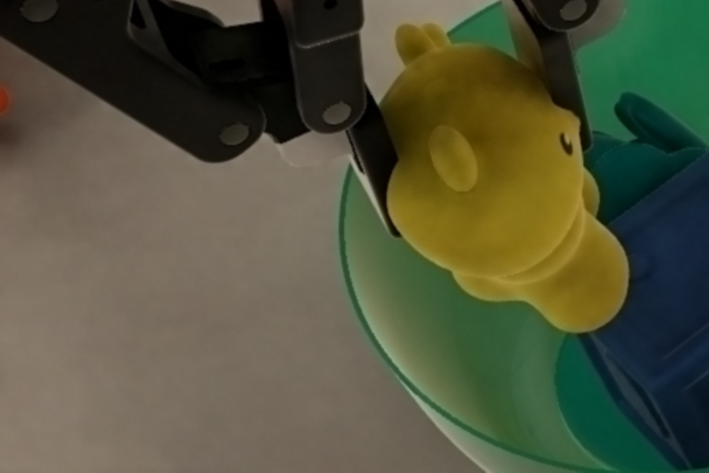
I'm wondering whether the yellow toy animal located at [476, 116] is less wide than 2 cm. No.
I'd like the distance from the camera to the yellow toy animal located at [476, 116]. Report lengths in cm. 36.1 cm.
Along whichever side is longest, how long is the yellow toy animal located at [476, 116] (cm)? 6.2 cm.
